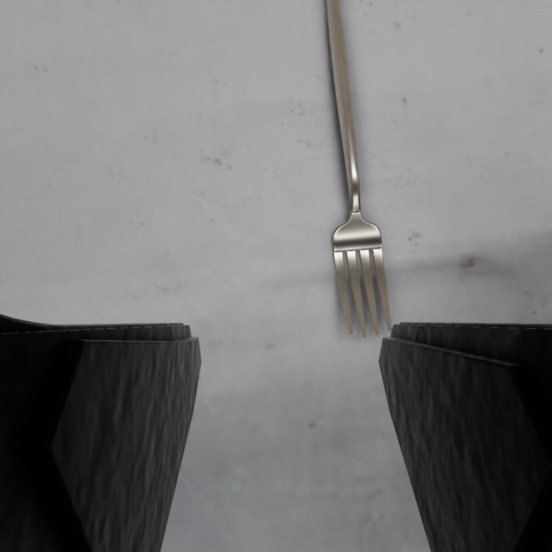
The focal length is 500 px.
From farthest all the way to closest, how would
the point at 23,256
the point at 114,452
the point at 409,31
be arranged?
the point at 409,31 > the point at 23,256 > the point at 114,452

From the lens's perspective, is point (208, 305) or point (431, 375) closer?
point (431, 375)

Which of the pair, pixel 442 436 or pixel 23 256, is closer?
pixel 442 436

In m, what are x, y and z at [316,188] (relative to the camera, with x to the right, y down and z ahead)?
(0.022, -0.048, 0.278)

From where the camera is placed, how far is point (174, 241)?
27.1cm

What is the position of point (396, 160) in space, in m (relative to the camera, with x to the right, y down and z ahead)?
(0.067, -0.064, 0.282)

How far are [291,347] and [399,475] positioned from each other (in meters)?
0.090

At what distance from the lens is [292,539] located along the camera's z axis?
0.867 ft

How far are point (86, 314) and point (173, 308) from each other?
4.5cm

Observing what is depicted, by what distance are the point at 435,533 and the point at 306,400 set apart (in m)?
0.194

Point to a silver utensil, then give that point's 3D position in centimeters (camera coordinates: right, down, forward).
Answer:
(353,230), at (4.2, -2.5, 27.4)

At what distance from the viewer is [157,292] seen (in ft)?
0.880

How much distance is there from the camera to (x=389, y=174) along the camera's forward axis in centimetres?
28.1

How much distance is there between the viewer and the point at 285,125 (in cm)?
27.9

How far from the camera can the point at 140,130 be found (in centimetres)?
27.4

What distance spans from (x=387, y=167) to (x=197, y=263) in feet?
0.388

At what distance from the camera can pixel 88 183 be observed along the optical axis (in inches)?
10.62

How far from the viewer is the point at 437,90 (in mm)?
286
